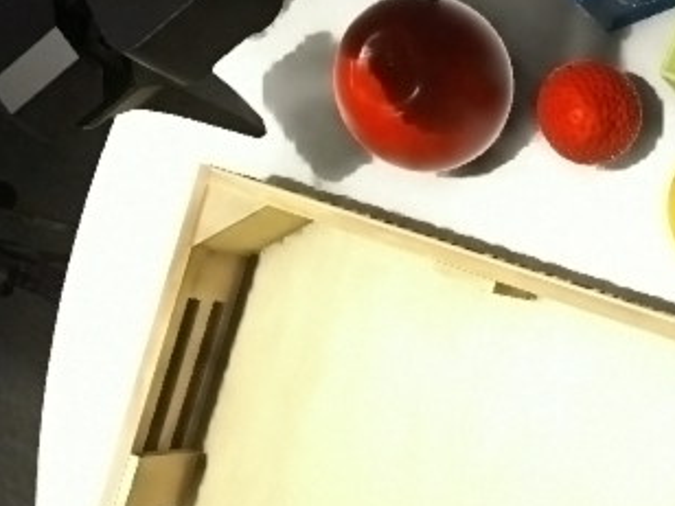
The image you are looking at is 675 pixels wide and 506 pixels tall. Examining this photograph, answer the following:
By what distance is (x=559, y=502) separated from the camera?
1.763 ft

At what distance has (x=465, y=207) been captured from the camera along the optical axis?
57.7cm

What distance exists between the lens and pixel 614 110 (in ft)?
1.669

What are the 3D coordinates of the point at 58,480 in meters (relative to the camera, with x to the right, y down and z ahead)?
(-0.143, 0.119, 0.666)

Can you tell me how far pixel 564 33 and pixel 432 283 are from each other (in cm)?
12.9

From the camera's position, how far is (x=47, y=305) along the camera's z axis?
5.270 feet

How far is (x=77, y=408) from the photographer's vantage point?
2.179 feet

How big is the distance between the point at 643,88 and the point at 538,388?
142 millimetres

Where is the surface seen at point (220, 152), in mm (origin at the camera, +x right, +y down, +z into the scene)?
(-57, -50, 639)

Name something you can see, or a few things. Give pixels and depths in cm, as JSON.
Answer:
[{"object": "red round fruit", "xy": [419, 77], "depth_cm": 51.4}, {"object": "red strawberry", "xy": [592, 95], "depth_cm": 50.7}]

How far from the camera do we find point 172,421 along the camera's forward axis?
1.984 feet

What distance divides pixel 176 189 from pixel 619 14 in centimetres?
24.1

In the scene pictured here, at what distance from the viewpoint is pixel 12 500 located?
1.605 metres

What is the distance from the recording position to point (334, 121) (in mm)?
612
